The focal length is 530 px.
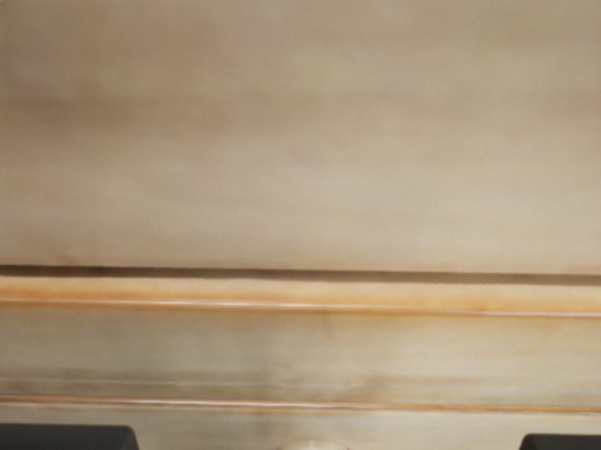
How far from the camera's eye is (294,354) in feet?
0.351

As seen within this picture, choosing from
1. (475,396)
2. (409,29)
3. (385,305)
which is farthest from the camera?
(475,396)

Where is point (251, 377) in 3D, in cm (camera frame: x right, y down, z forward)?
(-1.1, 3.3, 11.5)

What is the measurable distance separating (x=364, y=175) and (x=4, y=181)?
5.4cm

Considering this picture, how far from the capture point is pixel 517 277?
10.0cm

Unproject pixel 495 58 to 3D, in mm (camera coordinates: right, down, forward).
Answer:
(23, -20, 63)

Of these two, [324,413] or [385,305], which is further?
[324,413]

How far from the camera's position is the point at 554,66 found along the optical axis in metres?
0.064

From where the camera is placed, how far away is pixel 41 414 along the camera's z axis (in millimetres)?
132

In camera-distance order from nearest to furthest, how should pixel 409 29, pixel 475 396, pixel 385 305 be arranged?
1. pixel 409 29
2. pixel 385 305
3. pixel 475 396

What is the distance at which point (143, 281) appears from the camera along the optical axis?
3.90 inches

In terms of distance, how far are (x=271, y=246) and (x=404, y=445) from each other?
0.082 metres

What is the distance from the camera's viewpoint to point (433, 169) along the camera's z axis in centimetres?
7.6

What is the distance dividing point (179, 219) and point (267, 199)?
1.5 cm

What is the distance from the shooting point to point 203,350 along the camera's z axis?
107 mm

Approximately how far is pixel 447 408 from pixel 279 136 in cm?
8.5

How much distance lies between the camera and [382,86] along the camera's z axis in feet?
0.218

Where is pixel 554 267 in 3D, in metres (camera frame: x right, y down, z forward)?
(0.044, 0.007, 0.092)

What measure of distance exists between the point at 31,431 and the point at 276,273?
0.186 feet

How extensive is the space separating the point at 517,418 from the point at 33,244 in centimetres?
11.3

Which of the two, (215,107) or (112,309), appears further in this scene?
(112,309)

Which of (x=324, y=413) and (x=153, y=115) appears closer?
(x=153, y=115)

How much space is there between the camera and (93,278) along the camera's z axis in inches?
3.93
